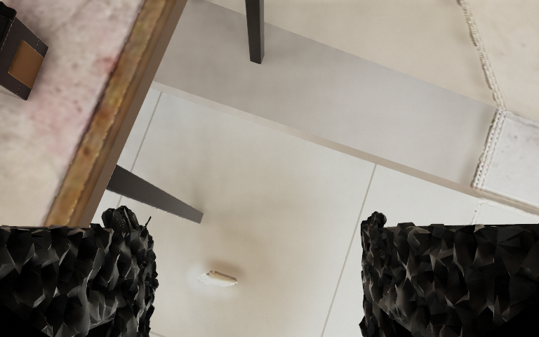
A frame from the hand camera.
The axial distance from the jaws to the surface at (37, 31) is 17 cm.
The axial distance from the jaws to the surface at (118, 79) is 16 cm.
The lateral and vertical move bringing the gripper in line with the surface at (118, 79) is 7 cm left and 2 cm up.
The axial distance from the jaws to the surface at (100, 102) is 16 cm.
For the fingers to point right at the surface at (37, 31), the wrist-cam view says move up.
The side offset from the fingertips to the surface at (37, 31) works out to 11 cm left.
Horizontally, the surface at (100, 102) is offset from the gripper to the left.
